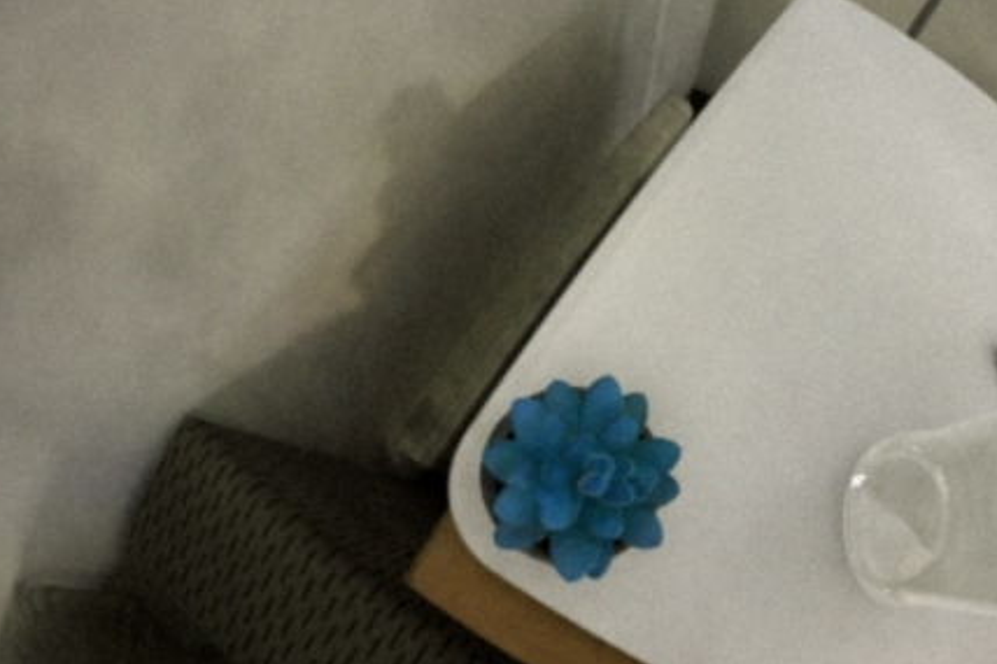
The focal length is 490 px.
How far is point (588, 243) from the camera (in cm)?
78.6
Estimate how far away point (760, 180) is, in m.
0.25
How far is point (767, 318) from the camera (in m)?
0.23
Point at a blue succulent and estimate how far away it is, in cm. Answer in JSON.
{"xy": [599, 490], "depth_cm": 13.4}
